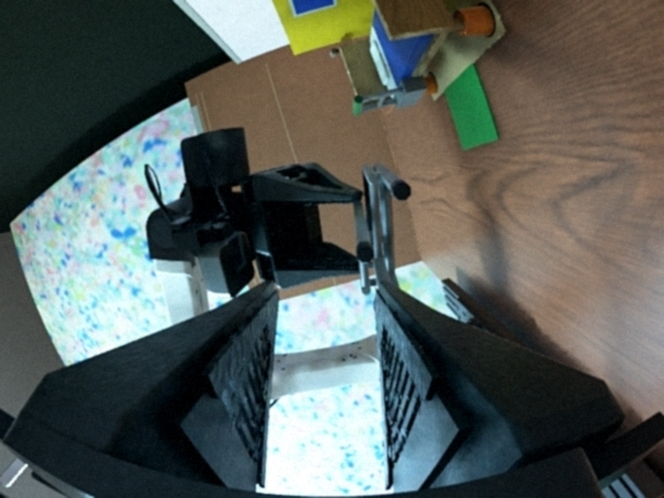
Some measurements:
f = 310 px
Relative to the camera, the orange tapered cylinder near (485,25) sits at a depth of 19.5cm.
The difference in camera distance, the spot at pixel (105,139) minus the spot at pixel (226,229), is 108.9cm.
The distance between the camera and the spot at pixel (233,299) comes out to 7.3cm.
